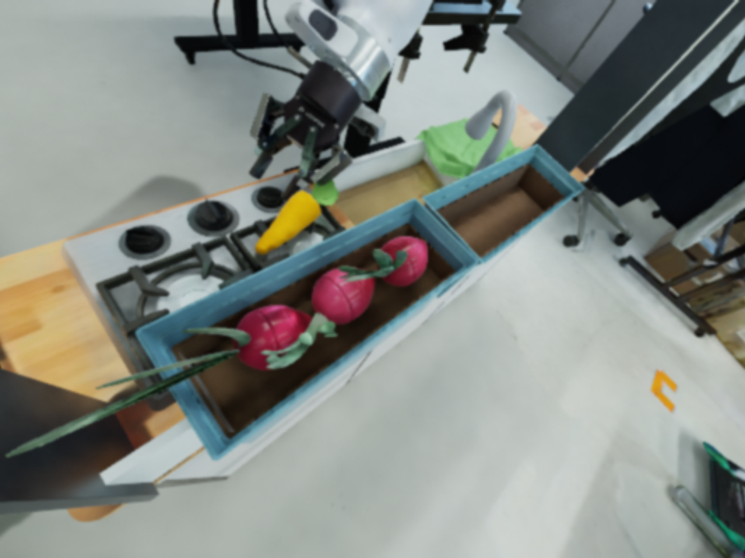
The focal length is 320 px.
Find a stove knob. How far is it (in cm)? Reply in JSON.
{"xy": [222, 214], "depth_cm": 41.2}
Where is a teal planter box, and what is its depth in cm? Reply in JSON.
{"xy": [515, 206], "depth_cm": 49.5}
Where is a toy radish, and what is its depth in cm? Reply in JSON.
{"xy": [283, 330], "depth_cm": 23.1}
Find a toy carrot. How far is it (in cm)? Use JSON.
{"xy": [294, 223], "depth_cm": 40.3}
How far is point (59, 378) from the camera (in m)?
0.30
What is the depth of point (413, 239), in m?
0.32
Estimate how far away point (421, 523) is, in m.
0.83
